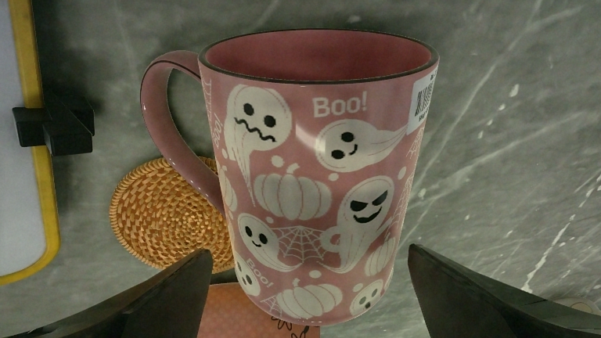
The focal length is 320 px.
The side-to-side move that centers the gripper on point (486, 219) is 0.14 metres to the right.
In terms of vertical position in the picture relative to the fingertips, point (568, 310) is further down.
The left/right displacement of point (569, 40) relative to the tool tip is 0.15 metres to the right.
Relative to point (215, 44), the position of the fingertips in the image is lower.
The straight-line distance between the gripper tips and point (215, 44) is 0.09 metres.
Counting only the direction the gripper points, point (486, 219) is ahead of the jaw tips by 0.07 metres.
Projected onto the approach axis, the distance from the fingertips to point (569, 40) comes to 0.10 metres.
